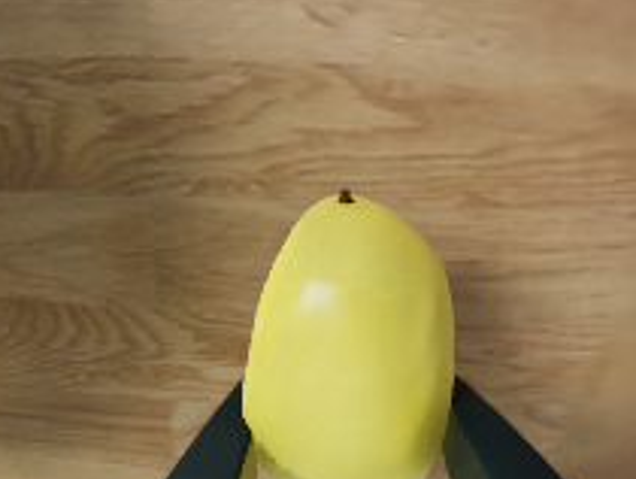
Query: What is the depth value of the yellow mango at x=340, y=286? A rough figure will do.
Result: It's roughly 0.12m from the lens.
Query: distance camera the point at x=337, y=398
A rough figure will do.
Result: It's roughly 0.12m from the lens.
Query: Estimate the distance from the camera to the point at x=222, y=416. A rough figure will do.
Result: 0.14m from the camera.
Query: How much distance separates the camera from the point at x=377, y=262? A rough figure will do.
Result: It's about 0.12m away.
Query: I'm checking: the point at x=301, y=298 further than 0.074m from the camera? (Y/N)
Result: Y
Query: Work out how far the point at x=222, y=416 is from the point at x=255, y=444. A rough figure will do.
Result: ~0.01m
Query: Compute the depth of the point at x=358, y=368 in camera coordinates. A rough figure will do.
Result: It's 0.12m away.
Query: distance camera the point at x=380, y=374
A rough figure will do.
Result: 0.12m from the camera.
